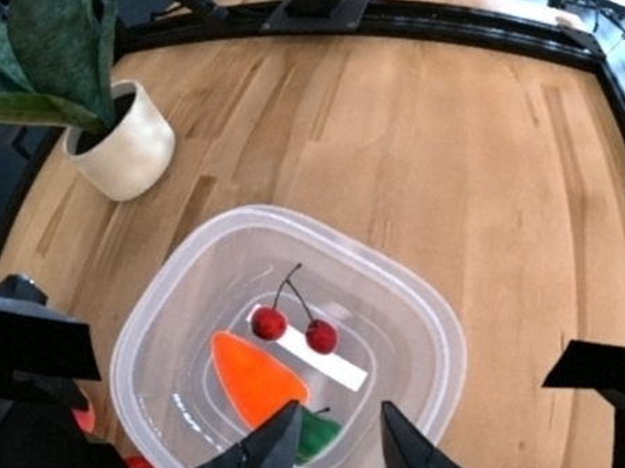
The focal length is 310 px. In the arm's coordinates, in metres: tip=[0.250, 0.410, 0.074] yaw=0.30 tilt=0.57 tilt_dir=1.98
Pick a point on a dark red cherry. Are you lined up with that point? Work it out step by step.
Dark red cherry: pixel (321, 332)
Where the gripper would land: (355, 393)
Offset right in the image: about -0.017 m
Offset up in the image: about 0.037 m
Image right, in the arm's axes = (cos(yaw), sin(yaw)) = (cos(0.30), sin(0.30)) = (0.955, 0.296)
Image up, in the arm's axes = (-sin(yaw), cos(yaw)) = (-0.296, 0.955)
Move = offset right * image right + offset up * image up = -0.017 * (0.955, 0.296) + 0.037 * (-0.296, 0.955) = (-0.027, 0.030) m
Target = tip + move = (0.250, 0.410) + (-0.027, 0.030) = (0.223, 0.440) m
Distance to move = sqrt((-0.027)^2 + 0.030^2) = 0.040 m
Lined up (within 0.02 m)? 0.040 >= 0.02, so no
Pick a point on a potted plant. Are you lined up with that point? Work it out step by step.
Potted plant: pixel (40, 72)
Where the gripper would land: (355, 393)
Offset right in the image: about -0.200 m
Offset up in the image: about 0.153 m
Image right, in the arm's axes = (cos(yaw), sin(yaw)) = (cos(0.30), sin(0.30)) = (0.955, 0.296)
Image up, in the arm's axes = (-sin(yaw), cos(yaw)) = (-0.296, 0.955)
Move = offset right * image right + offset up * image up = -0.200 * (0.955, 0.296) + 0.153 * (-0.296, 0.955) = (-0.236, 0.087) m
Target = tip + move = (0.250, 0.410) + (-0.236, 0.087) = (0.014, 0.497) m
Distance to move = sqrt((-0.236)^2 + 0.087^2) = 0.252 m
Lined up (within 0.02 m)? 0.252 >= 0.02, so no
